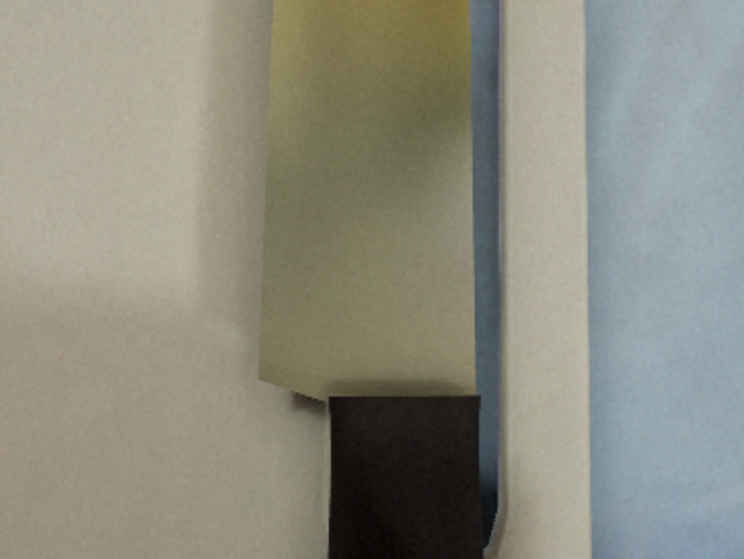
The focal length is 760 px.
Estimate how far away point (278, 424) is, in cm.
12.4
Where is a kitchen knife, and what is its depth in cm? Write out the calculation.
Position in the image: (331, 313)
Edges: (261, 309), (474, 303)
Size in pixels = √((474 − 261)² + (309 − 303)²) = 213 px
Real size ≈ 3.0 cm
Depth = focal length × real size ÷ size in pixels = 760 × 3.0 ÷ 213 = 10.7 cm
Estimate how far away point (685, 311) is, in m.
0.136
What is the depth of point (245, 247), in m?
0.127
